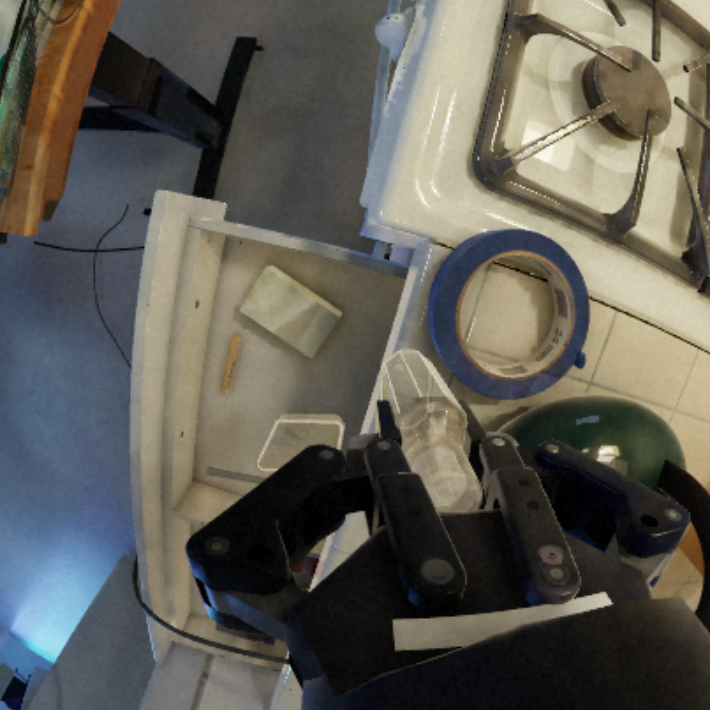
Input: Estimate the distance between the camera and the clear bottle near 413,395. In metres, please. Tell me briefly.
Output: About 0.146 m.
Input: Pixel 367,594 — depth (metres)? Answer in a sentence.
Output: That's 0.068 m.
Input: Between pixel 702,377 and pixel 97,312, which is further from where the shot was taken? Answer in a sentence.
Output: I think pixel 97,312.
